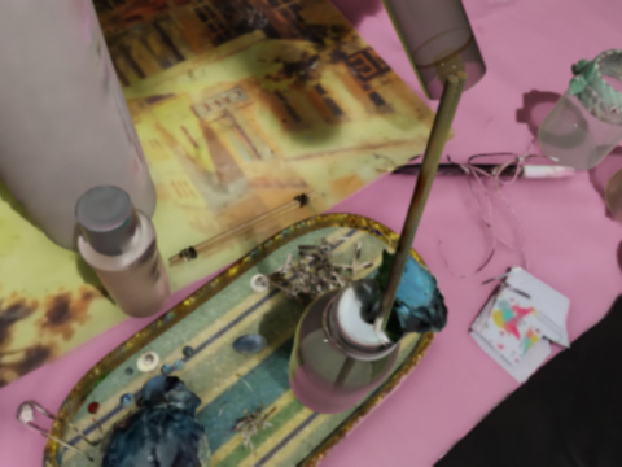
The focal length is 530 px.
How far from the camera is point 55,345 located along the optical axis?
29.7 centimetres

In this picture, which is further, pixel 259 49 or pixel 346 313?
pixel 259 49

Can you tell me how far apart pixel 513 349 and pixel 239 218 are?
19.1 centimetres

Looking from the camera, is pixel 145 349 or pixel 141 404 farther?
pixel 145 349

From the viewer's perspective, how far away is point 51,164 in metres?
0.243

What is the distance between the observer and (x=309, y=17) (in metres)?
0.443

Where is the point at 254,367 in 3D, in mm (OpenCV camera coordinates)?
(-31, 75, 295)

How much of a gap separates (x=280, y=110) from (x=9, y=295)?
213mm

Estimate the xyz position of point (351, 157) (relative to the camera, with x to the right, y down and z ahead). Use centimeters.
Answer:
(2.9, -5.4, 37.6)

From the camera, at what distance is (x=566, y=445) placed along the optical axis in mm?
297

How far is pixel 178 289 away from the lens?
31.9 centimetres

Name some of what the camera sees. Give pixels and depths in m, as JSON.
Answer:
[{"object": "folded printed papers", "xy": [524, 332], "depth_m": 0.324}, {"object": "clear bottle", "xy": [363, 350], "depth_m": 0.200}]

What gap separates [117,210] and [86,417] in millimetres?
116

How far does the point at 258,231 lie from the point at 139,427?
0.450 ft

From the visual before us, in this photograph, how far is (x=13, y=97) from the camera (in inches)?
8.06

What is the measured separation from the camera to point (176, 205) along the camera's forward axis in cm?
34.6

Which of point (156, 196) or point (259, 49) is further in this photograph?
point (259, 49)

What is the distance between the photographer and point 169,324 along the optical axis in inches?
11.83
